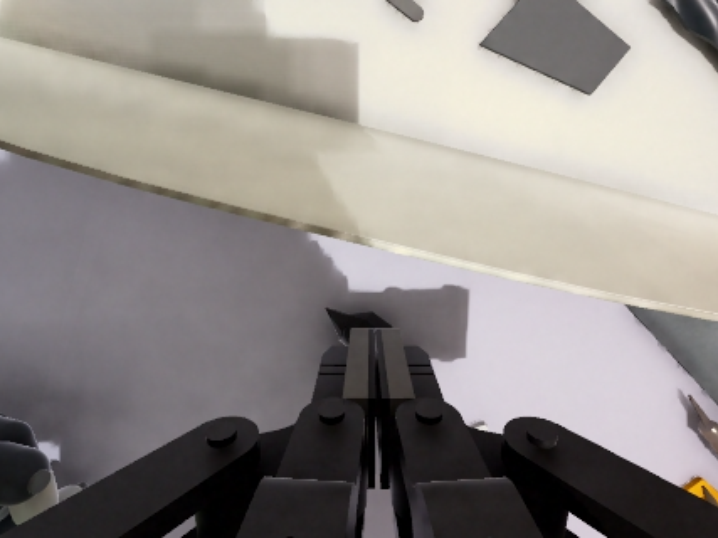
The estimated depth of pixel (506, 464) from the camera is 69 mm.
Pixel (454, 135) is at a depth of 121 mm.
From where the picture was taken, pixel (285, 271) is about 134 mm away.
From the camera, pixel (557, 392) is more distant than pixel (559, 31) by 35 mm.
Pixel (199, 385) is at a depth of 146 mm.
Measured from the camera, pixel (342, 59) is 116 mm away.
